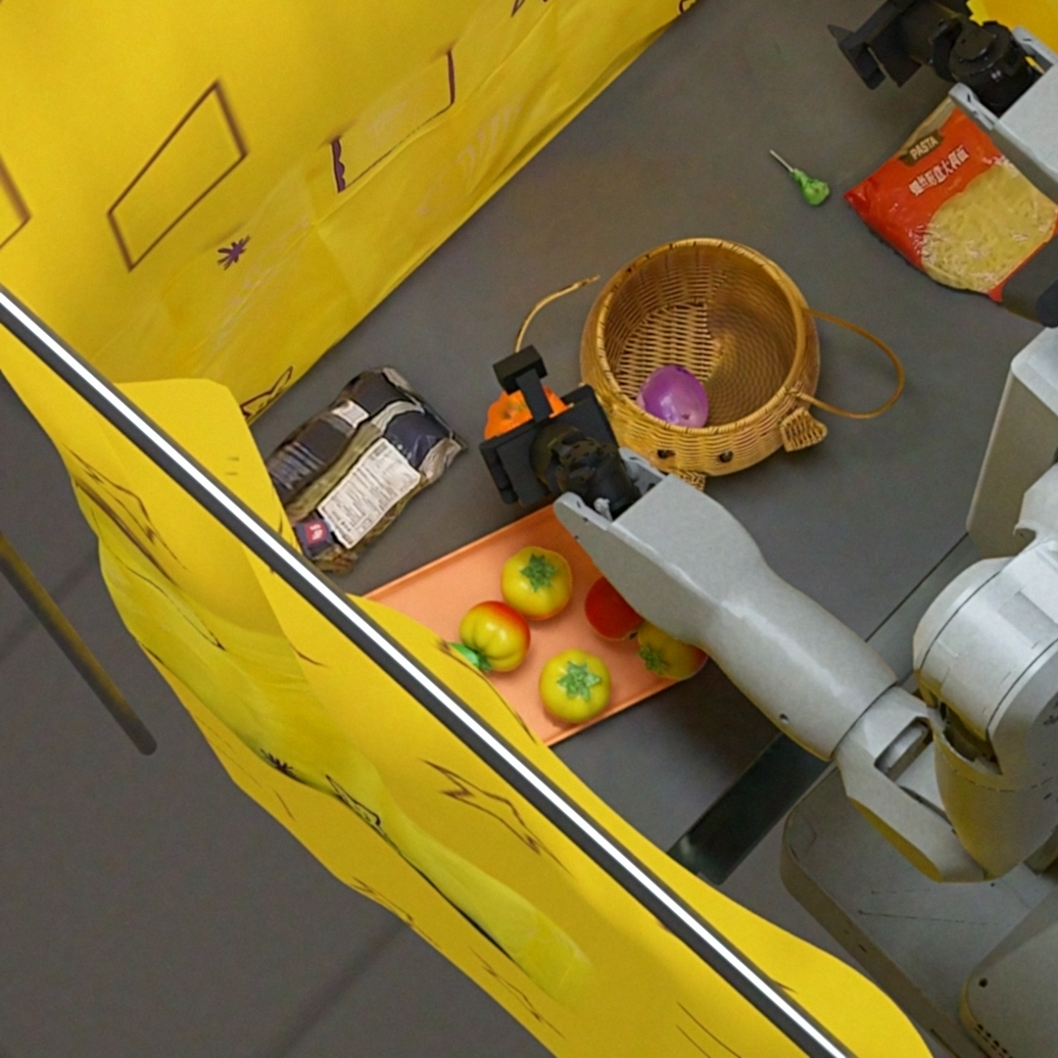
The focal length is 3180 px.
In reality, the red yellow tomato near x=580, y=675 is seven centimetres wide.
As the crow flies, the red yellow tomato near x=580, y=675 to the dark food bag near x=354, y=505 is twenty-nine centimetres.
